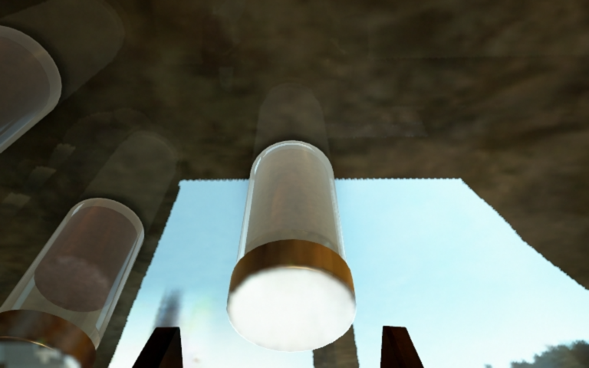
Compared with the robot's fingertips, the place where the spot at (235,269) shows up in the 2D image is higher.
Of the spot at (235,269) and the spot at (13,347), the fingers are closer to the spot at (235,269).
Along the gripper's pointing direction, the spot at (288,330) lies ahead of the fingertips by 0.7 centimetres.
